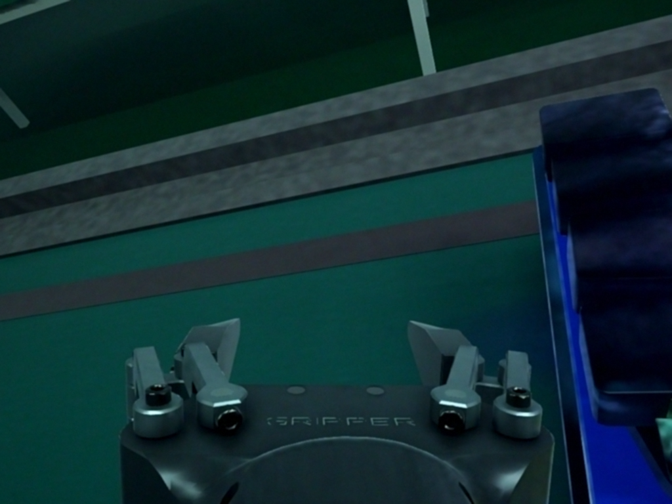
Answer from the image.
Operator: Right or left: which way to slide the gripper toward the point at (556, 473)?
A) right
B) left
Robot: A
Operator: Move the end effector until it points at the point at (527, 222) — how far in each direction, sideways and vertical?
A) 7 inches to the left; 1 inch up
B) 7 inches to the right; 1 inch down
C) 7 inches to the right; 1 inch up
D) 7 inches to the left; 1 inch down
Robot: C
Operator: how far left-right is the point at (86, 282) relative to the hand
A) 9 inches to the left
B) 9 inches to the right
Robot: A
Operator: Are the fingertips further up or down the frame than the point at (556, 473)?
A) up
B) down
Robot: A
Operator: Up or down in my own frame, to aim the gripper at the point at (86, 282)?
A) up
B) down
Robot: B
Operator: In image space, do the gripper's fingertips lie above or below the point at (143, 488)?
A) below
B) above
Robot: B
